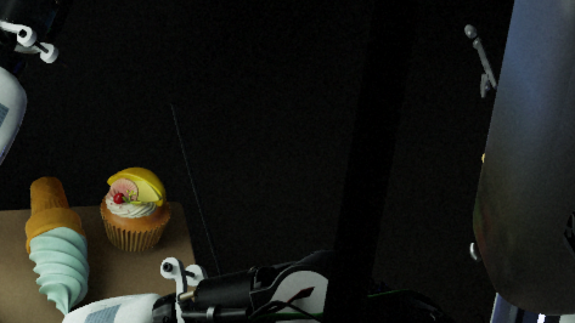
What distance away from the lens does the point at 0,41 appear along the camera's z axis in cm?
199.9

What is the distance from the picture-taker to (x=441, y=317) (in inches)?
60.56

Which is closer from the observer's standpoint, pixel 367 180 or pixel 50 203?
pixel 367 180

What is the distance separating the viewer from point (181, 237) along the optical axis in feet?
7.03

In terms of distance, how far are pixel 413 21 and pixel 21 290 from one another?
42.73 inches

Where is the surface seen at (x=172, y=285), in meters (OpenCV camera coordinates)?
(-0.108, 0.117, 2.091)

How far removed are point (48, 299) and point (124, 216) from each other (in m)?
0.11

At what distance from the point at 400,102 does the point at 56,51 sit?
0.95m

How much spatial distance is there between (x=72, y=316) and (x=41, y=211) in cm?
42.9

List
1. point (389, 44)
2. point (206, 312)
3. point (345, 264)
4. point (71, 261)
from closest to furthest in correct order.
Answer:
point (389, 44) → point (345, 264) → point (206, 312) → point (71, 261)

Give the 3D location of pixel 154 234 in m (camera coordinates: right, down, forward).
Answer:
(-0.125, 0.070, 2.109)

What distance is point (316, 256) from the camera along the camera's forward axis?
156.1 cm

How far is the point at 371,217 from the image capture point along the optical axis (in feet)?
3.67

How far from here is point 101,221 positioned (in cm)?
214.7

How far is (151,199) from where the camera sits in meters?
2.09

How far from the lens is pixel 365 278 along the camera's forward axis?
115.0cm

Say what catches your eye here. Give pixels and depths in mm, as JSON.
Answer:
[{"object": "ice cream cone", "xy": [50, 247], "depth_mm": 2052}, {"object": "cupcake", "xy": [134, 194], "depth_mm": 2099}]

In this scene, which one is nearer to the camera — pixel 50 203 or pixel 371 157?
pixel 371 157
